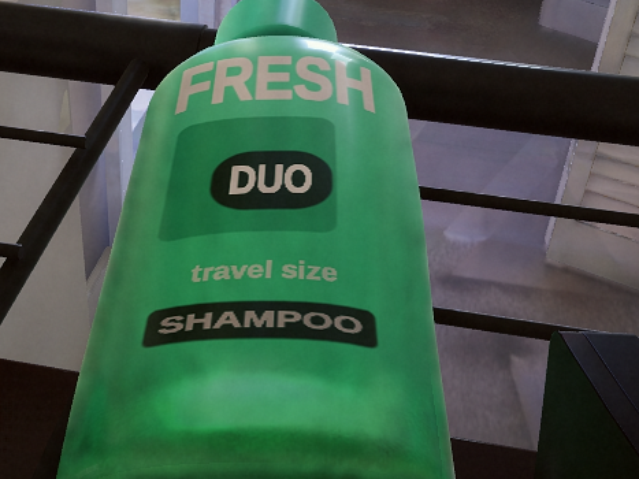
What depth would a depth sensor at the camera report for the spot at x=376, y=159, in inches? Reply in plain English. Along the camera's viewing axis, the spot at x=376, y=159 is 4.9 inches out.
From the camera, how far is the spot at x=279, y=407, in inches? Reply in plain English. The z-distance from the camera to the spot at x=279, y=407 is 3.5 inches.
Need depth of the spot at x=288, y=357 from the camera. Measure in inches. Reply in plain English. The image puts the spot at x=288, y=357 at a depth of 3.7 inches.
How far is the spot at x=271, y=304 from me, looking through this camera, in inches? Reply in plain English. Relative to the camera, the spot at x=271, y=304 sits at a depth of 3.9 inches.
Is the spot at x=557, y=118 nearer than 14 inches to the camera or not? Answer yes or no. yes
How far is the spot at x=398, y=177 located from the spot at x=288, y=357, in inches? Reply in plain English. The actual distance between the spot at x=398, y=177 and the spot at x=288, y=357 is close to 1.5 inches.
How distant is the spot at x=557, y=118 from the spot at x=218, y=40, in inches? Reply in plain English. distance from the spot at x=218, y=40 to the spot at x=557, y=118 is roughly 2.7 inches
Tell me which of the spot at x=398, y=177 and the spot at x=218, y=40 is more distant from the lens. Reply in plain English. Comparing the spot at x=398, y=177 with the spot at x=218, y=40, the object at greater depth is the spot at x=218, y=40.
